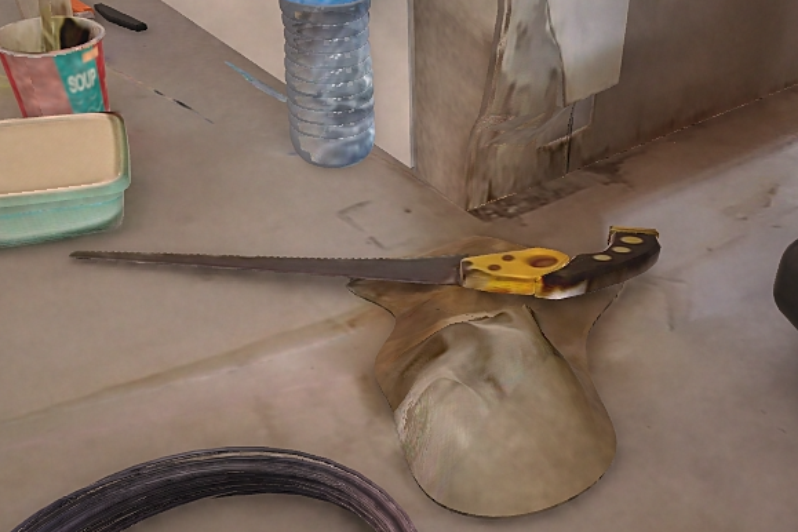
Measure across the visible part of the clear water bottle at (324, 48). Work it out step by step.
Real size ≈ 8.3 cm
Edge pixels: (284, 49), (370, 47)
Size in pixels = √((370 − 284)² + (49 − 47)²) = 86 px
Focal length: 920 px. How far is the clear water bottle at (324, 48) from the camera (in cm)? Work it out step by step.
Distance = focal length × real size / size in pixels = 920 × 8.3 / 86 = 88.8 cm
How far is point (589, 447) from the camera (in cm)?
62.0
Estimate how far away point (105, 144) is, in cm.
86.8
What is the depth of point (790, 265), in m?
0.65
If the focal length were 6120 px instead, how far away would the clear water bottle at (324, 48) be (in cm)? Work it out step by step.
Distance = focal length × real size / size in pixels = 6120 × 8.3 / 86 = 590.7 cm
